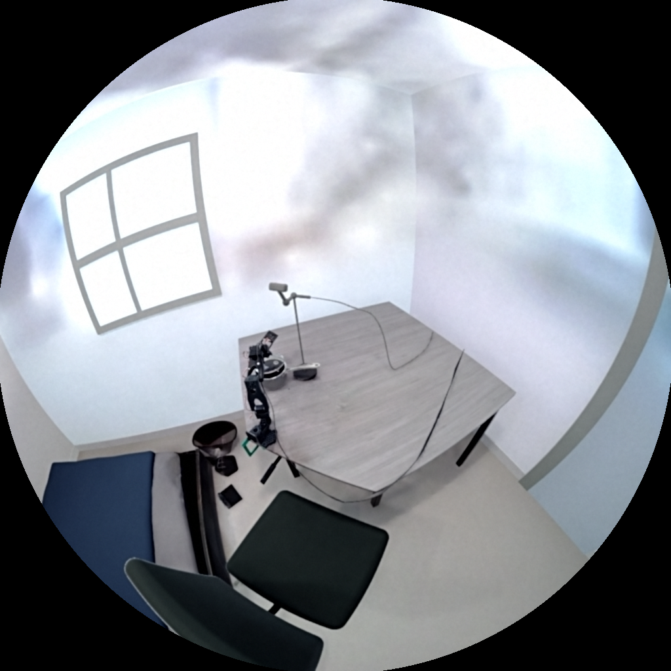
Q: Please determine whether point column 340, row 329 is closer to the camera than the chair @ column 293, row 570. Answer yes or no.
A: No
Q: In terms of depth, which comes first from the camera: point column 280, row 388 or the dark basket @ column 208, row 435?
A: Point column 280, row 388
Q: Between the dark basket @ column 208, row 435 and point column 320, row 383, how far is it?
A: 1102 mm
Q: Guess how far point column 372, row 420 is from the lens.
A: 869 mm
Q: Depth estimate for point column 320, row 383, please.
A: 1070 mm
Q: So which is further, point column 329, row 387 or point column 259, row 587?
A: Point column 329, row 387
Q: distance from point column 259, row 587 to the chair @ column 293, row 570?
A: 154 mm
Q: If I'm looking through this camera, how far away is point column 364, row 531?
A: 655 mm
